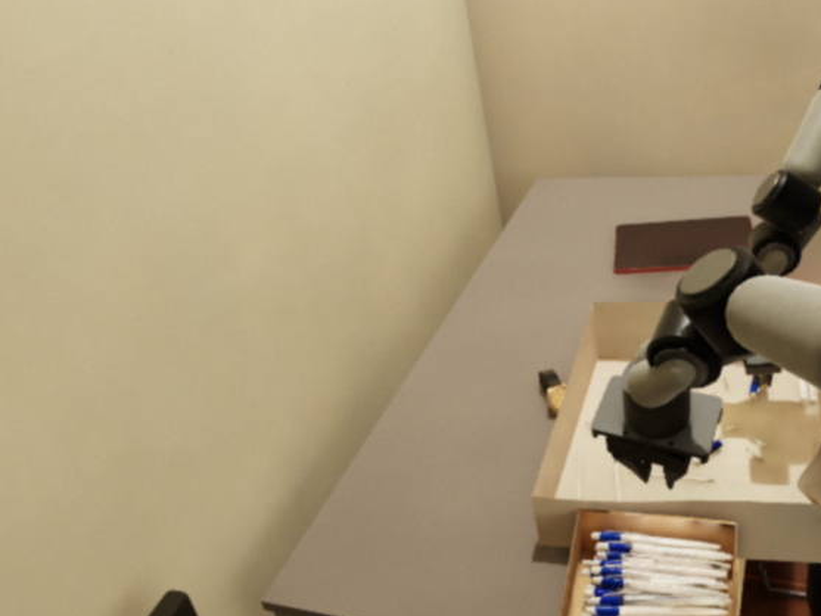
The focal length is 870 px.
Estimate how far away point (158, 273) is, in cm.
96.1
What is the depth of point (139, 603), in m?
0.941
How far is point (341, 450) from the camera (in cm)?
136.8
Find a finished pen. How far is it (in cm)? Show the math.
Pixel: (633, 538)
Edge pixels: (591, 534), (716, 544)
Size in pixels = √((716 - 591)² + (544 - 534)²) = 125 px
True size ≈ 13.5 cm
Distance = focal length × true size / size in pixels = 870 × 13.5 / 125 = 94.0 cm
